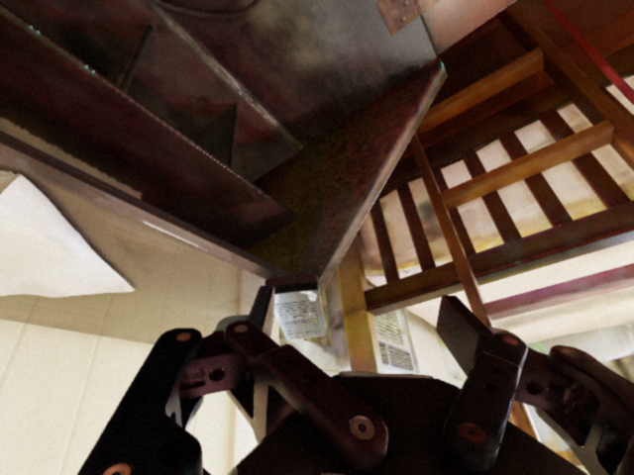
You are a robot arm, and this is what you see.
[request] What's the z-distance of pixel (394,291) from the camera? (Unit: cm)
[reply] 83.6 cm
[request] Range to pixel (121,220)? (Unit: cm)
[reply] 22.4 cm
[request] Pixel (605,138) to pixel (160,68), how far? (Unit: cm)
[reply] 83.5 cm
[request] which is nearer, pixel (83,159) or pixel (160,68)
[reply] Pixel (83,159)
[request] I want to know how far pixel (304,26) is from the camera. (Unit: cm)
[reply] 36.0 cm
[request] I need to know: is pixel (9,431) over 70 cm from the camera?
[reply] Nope
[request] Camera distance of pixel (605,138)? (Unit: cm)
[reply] 65.2 cm
